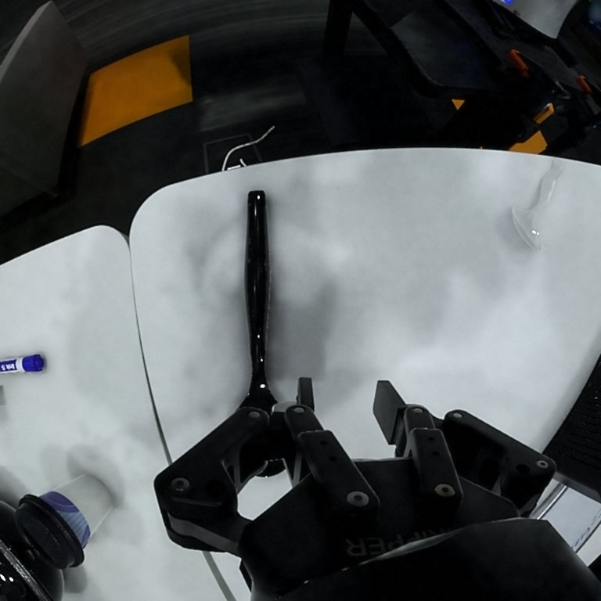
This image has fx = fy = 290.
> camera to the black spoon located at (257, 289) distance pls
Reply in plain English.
Depth: 23 cm.
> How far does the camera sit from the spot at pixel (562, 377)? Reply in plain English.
26 cm.
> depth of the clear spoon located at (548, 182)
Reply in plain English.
27 cm or so.
